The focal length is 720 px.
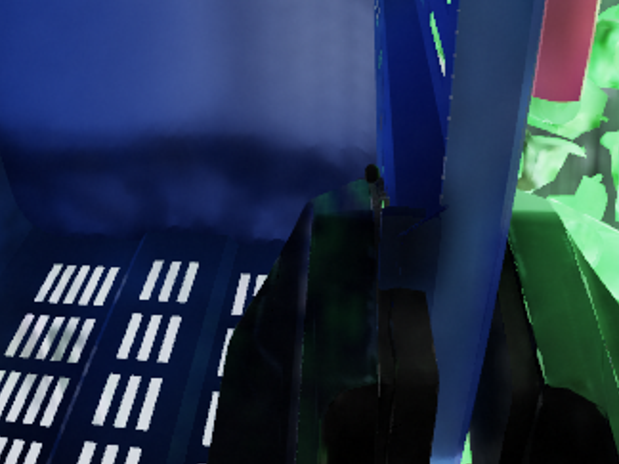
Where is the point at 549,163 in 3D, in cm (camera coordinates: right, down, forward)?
(10.2, -3.0, 29.3)

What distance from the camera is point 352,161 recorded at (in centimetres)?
22.7

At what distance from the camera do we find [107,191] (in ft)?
0.81

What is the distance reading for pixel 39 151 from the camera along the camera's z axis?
241 mm

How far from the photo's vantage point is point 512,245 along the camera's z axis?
0.224 feet

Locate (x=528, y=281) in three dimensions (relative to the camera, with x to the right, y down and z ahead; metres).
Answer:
(0.020, 0.004, 0.064)

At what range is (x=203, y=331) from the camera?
8.68 inches

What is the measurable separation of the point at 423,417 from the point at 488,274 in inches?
0.55

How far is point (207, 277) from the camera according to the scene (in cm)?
23.7

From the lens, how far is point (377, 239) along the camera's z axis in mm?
72

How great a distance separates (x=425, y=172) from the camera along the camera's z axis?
2.54 inches

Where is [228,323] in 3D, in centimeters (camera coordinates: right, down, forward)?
(-2.6, 2.9, 22.7)

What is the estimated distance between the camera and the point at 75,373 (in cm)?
21.5
